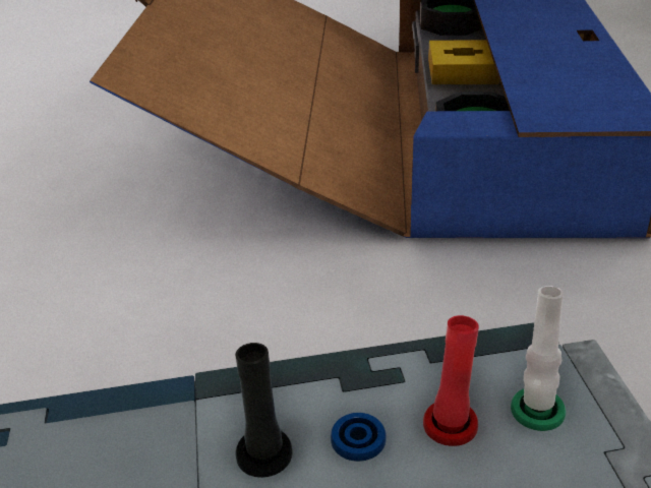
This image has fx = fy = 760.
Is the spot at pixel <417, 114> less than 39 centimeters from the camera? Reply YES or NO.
NO
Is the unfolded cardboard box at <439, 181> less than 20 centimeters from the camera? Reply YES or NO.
NO
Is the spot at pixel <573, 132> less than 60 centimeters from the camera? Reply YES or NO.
YES
